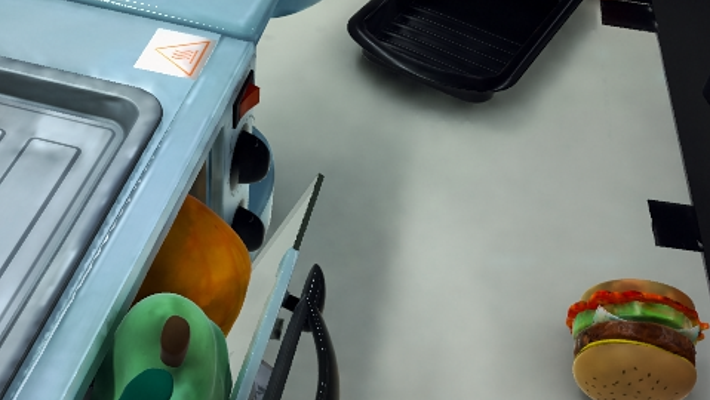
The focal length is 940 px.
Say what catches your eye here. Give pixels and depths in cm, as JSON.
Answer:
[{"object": "toy hamburger", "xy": [645, 338], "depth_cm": 53.7}, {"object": "black baking tray", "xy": [495, 2], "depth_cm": 90.8}, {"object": "green toy pear", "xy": [157, 375], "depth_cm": 30.5}]

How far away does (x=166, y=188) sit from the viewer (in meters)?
0.384

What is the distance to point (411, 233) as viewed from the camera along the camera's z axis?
67.1cm

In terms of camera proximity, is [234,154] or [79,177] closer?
[79,177]

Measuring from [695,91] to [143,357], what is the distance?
209.8cm

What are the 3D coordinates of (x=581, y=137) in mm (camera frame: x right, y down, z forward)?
(183, -51, 774)

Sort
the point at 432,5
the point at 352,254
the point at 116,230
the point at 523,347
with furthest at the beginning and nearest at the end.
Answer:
the point at 432,5, the point at 352,254, the point at 523,347, the point at 116,230

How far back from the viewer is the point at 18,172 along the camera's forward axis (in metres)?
0.389

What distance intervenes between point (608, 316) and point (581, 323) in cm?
2.2

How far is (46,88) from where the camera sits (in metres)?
0.421

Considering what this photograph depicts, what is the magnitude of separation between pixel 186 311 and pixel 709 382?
40.7 cm

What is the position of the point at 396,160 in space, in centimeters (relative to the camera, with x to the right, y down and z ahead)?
(3.2, -3.0, 72.7)

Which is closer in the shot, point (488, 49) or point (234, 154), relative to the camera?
point (234, 154)

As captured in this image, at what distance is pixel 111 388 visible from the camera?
1.094 ft

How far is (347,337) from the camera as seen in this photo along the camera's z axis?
1.955 feet

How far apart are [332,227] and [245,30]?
0.229 metres

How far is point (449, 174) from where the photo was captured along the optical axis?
72.2cm

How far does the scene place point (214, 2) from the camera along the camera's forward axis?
479 millimetres
